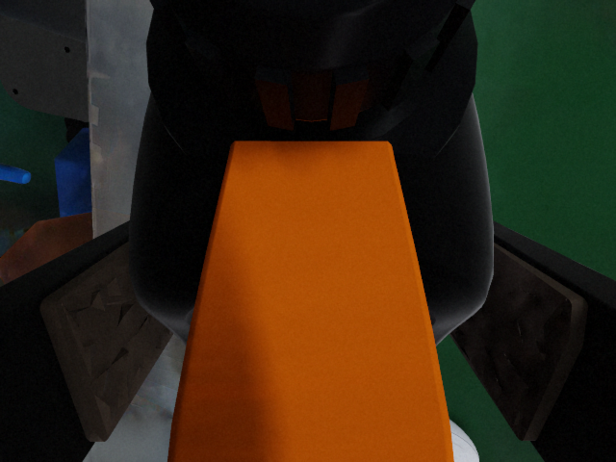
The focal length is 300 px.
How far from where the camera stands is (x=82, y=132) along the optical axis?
78.8cm

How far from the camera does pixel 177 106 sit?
0.03m

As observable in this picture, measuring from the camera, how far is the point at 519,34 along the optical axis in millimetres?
316

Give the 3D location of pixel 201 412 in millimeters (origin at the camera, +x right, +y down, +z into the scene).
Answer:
(-6, 11, 18)

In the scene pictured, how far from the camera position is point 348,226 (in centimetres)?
2.4

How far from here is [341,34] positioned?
20mm

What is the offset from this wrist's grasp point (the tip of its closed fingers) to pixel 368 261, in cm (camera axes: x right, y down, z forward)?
(0.4, -0.2, -5.9)

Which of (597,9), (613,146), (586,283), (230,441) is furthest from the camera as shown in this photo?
(613,146)

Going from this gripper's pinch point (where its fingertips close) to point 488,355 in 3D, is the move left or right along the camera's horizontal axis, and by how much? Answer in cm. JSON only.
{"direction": "right", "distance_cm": 3.1}

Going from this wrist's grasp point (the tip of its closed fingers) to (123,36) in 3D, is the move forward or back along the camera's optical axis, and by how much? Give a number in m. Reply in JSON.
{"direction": "forward", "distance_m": 0.197}

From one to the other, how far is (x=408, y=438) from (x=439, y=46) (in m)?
0.03

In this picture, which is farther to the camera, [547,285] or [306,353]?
[547,285]

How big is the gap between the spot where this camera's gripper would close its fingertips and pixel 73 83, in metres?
0.90

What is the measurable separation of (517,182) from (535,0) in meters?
0.19

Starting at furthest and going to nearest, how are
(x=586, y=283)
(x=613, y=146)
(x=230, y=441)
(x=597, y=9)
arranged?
(x=613, y=146), (x=597, y=9), (x=586, y=283), (x=230, y=441)

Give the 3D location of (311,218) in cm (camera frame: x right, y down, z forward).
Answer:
(0.0, -0.1, 2.5)

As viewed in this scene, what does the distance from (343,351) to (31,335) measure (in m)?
0.04

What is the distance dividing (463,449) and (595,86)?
53.7cm

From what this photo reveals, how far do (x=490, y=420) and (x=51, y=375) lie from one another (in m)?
0.67

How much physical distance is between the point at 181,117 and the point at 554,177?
18.43 inches

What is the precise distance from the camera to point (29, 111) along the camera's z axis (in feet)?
3.25

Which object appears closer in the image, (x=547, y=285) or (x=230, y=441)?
(x=230, y=441)

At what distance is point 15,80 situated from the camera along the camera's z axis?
697 millimetres

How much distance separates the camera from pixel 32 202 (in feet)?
3.62

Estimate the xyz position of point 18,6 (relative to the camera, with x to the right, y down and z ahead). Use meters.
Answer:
(-0.392, -0.305, 0.403)

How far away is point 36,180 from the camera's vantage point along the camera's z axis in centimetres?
107.4

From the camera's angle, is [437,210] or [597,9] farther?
[597,9]
